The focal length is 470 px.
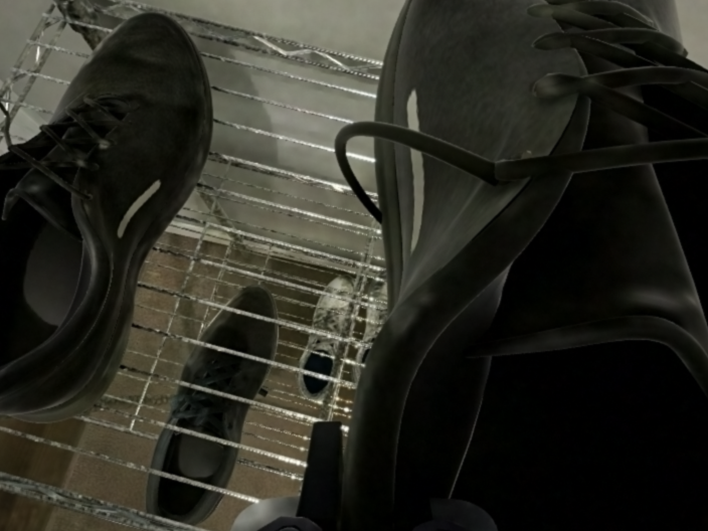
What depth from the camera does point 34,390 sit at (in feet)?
0.859

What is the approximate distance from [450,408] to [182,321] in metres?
1.215

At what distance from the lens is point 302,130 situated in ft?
2.068

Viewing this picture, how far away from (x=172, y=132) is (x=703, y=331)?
33.1 cm

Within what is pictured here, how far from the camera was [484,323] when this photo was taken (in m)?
0.085

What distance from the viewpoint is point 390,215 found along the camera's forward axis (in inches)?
6.25

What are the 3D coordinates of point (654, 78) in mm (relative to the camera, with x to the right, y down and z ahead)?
(52, -33, 80)

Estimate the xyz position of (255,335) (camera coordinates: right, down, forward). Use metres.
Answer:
(-0.121, 0.086, 0.581)

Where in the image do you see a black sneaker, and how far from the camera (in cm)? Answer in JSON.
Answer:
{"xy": [39, 325], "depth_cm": 31.3}

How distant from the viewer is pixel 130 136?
0.302m

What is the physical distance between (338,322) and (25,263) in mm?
704

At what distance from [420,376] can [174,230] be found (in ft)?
4.146

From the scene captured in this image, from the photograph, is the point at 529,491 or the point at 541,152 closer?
the point at 541,152

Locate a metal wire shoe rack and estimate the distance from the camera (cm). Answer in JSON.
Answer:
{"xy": [155, 400], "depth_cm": 84.7}

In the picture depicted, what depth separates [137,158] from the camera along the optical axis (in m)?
0.302

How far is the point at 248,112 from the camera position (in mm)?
617

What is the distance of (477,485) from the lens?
0.135 metres

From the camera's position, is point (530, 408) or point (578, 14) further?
point (530, 408)

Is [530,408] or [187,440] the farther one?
[187,440]
